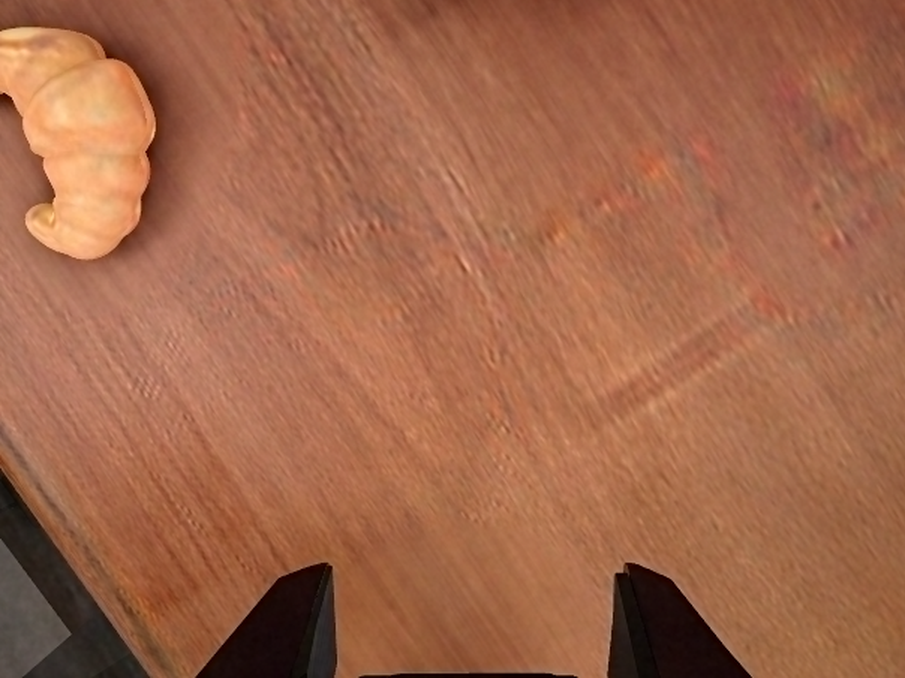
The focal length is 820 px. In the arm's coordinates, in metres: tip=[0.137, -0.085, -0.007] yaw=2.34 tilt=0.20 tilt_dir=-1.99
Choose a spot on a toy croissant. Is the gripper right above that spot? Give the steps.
Toy croissant: pixel (102, 193)
Spot straight below the gripper: (495, 490)
Gap right in the image: about -0.105 m
Gap up in the image: about 0.085 m
Image right, in the arm's axes = (cos(yaw), sin(yaw)) = (cos(2.34), sin(2.34)) = (-0.696, 0.718)
Image up, in the arm's axes = (-sin(yaw), cos(yaw)) = (-0.718, -0.696)
Move = gap right * image right + gap up * image up = -0.105 * (-0.696, 0.718) + 0.085 * (-0.718, -0.696) = (0.012, -0.135) m
New position = tip + move = (0.137, -0.085) + (0.012, -0.135) = (0.149, -0.220) m
Distance to move = sqrt(0.012^2 + (-0.135)^2) = 0.136 m
Lined up (within 0.02 m)? 0.136 >= 0.02, so no
